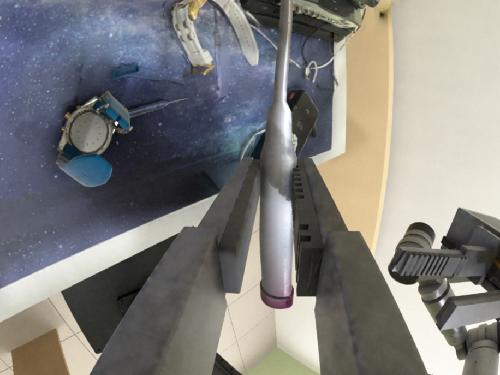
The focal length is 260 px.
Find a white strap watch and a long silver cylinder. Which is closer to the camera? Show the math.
White strap watch: pixel (192, 46), depth ≈ 24.4 cm
Long silver cylinder: pixel (280, 230), depth ≈ 8.8 cm
Depths: 8.8 < 24.4
Closer to the camera: long silver cylinder
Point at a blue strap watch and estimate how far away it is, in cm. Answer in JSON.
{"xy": [95, 130], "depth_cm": 20.3}
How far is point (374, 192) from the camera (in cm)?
104.4
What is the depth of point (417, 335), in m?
1.155
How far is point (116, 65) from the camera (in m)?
0.211
